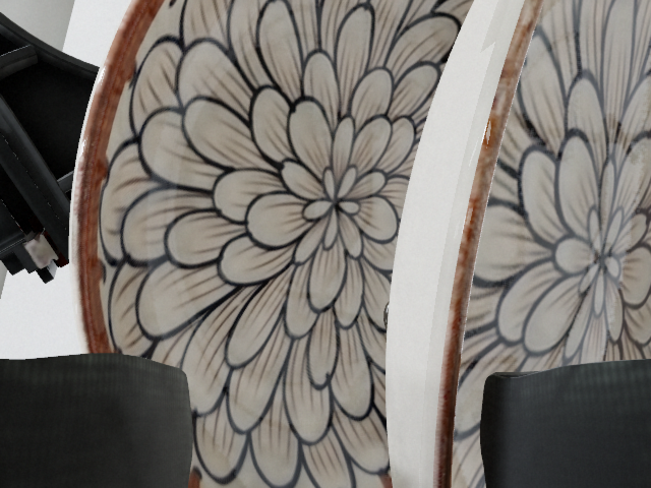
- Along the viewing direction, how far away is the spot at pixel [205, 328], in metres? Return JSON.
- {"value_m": 0.20}
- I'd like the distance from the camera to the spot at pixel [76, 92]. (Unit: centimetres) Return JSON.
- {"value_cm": 24}
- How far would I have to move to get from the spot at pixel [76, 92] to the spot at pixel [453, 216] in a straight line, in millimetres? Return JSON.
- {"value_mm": 195}
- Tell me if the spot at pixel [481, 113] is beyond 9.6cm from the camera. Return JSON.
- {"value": false}
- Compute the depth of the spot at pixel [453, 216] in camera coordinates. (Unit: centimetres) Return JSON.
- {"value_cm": 7}
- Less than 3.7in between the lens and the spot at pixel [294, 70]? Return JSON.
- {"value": false}
